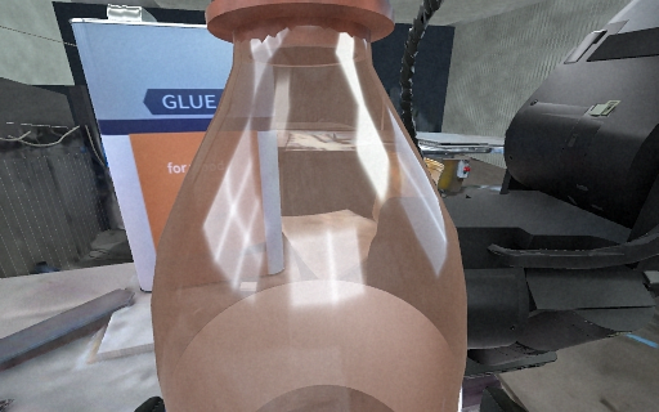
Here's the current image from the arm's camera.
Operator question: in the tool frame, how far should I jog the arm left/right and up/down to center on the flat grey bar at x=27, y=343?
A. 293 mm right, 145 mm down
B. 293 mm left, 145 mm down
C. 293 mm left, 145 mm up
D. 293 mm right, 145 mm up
B. 293 mm left, 145 mm down

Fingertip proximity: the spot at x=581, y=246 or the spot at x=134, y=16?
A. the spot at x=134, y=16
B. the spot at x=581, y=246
B. the spot at x=581, y=246

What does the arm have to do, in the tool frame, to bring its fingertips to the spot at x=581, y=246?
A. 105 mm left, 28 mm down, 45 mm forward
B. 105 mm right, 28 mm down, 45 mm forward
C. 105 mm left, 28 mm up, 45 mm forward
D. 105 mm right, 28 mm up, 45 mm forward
D. 105 mm right, 28 mm up, 45 mm forward

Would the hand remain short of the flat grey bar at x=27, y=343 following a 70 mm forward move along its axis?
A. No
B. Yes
B. Yes

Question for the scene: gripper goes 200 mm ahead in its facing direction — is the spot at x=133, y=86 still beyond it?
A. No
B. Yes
B. Yes

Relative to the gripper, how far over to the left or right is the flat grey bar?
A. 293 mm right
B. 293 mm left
B. 293 mm left

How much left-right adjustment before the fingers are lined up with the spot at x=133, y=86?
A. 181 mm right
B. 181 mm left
B. 181 mm left

